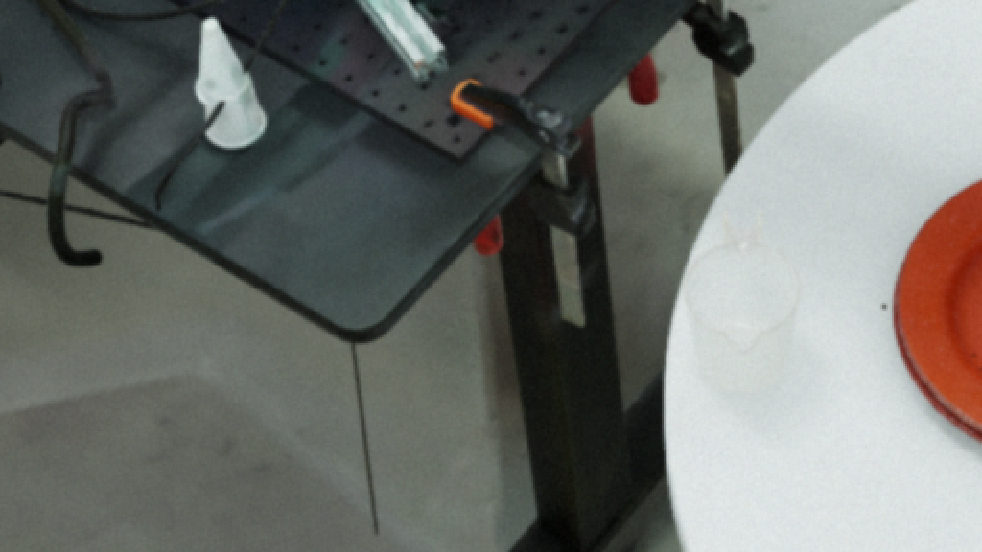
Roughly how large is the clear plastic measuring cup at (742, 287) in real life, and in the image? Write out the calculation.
True size ≈ 11.5 cm
Endpoints: (742, 230), (742, 392)
Apparent size = 392 - 230 = 162 px
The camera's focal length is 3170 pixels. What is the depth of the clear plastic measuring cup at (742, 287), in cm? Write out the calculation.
Distance from the camera = focal length * true size / apparent size = 3170 * 11.5 / 162 = 225.0 cm
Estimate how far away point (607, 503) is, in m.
2.933
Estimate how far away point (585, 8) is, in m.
2.394
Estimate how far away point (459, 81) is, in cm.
234.4
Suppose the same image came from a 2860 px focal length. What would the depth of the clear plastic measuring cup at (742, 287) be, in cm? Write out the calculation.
Distance from the camera = focal length * true size / apparent size = 2860 * 11.5 / 162 = 203.0 cm
